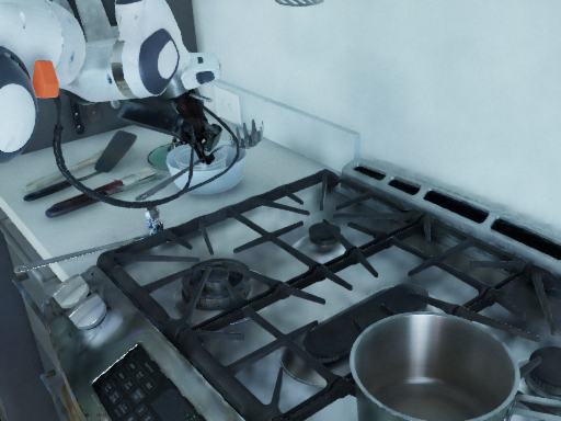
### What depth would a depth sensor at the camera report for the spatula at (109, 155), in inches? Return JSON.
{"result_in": 60.6}

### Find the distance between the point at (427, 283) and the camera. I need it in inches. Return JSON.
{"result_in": 43.5}

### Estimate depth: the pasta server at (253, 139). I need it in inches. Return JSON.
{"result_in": 54.0}

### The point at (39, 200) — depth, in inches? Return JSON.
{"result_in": 55.3}

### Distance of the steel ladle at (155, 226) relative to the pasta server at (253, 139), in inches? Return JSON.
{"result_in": 12.0}

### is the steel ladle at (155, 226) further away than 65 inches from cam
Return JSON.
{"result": false}

